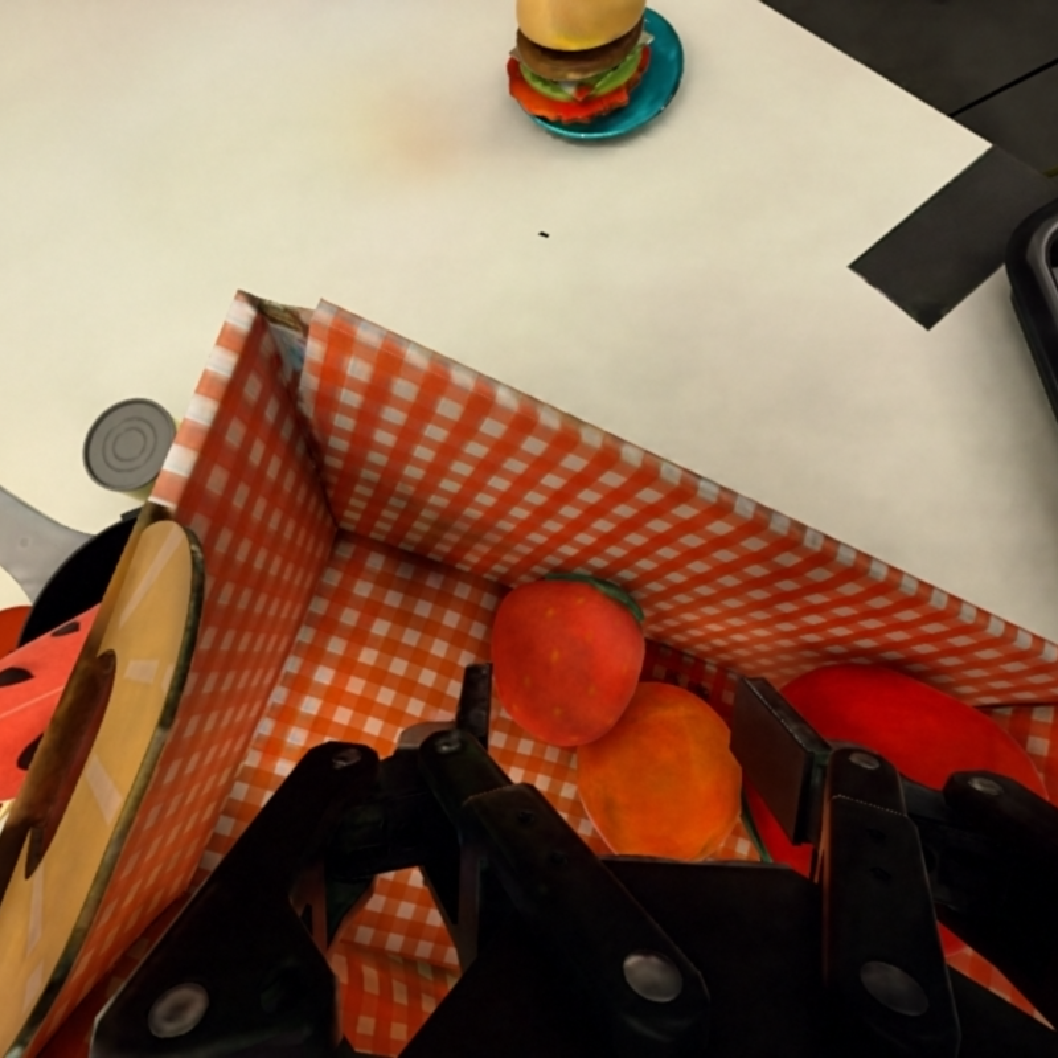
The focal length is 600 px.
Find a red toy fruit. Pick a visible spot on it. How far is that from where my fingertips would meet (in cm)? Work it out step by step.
Where the fingertips would meet: pixel (609, 695), depth ≈ 16.7 cm
Red toy fruit: pixel (586, 677), depth ≈ 17.2 cm
Forward = object depth - fingertip depth = 17.2 - 16.7 = 0.5 cm
Right of the fingertips ≈ -0.5 cm
Down from the fingertips ≈ -0.3 cm
Distance = sqrt(forward^2 + right^2 + down^2) = sqrt(0.5^2 + (-0.5)^2 + (-0.3)^2) = 0.8 cm
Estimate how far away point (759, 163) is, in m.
0.332
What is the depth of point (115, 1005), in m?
0.063
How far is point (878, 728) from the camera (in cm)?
16.7
